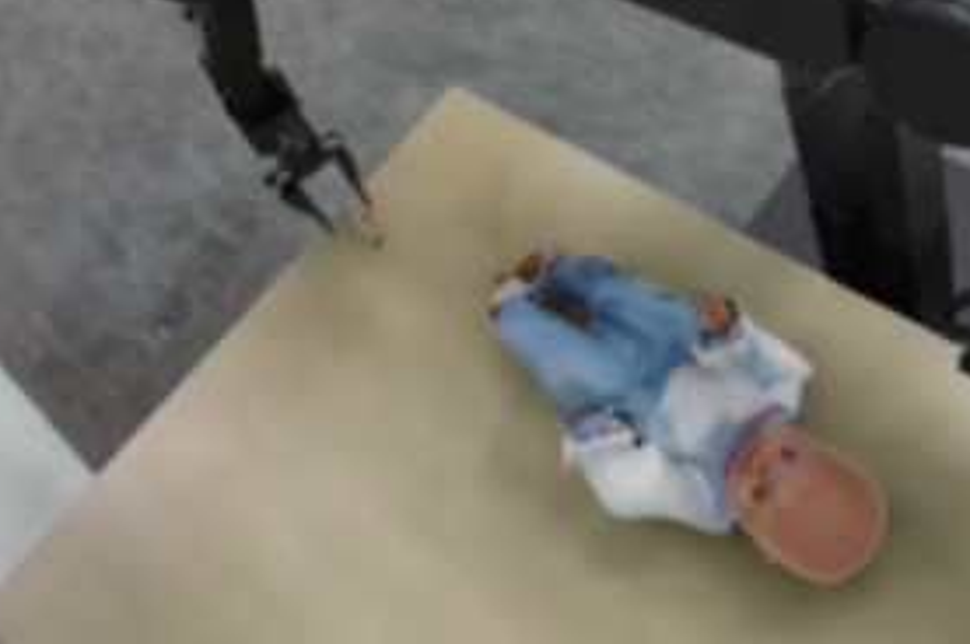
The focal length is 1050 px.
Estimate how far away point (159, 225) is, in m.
2.47
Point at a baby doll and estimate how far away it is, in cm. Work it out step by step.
Pixel: (754, 477)
Edges: (651, 517), (724, 294)
Apparent span = sqrt((724 - 651)**2 + (517 - 294)**2) = 235 px
Actual span ~ 21.0 cm
Depth = focal length * actual span / apparent span = 1050 * 21.0 / 235 = 93.8 cm
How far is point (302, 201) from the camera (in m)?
1.23
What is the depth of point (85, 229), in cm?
254.0
